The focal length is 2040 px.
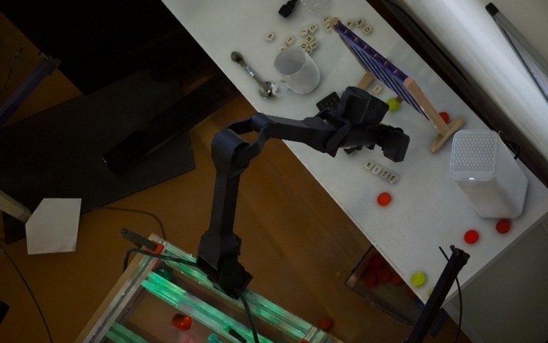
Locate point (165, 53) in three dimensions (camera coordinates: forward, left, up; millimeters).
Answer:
(5665, 303, 328)

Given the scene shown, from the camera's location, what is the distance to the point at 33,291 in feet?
18.300

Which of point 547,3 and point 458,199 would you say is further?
point 458,199

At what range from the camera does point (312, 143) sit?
13.984 feet

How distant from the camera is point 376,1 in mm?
5559

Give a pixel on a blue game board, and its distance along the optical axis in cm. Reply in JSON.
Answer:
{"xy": [358, 47], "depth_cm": 442.5}

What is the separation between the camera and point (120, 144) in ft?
18.404

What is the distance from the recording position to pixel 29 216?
568.9cm

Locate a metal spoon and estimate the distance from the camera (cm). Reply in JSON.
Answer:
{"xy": [267, 87], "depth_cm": 477.5}

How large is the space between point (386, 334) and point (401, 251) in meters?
0.690

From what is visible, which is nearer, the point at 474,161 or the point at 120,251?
the point at 474,161

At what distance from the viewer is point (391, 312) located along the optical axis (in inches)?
190.75

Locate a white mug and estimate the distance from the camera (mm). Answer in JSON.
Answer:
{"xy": [293, 56], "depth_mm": 4710}

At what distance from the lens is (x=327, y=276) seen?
521.3cm

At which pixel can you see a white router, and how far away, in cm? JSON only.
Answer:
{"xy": [499, 179], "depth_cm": 419.9}

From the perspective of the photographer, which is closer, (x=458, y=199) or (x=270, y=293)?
(x=458, y=199)

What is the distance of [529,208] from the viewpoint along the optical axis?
433.0 cm

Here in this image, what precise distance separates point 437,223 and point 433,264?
0.326 ft

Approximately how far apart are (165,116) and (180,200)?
0.244 m

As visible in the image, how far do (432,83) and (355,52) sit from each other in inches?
7.59

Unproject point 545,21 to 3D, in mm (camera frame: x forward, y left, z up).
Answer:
(2702, -360, 199)
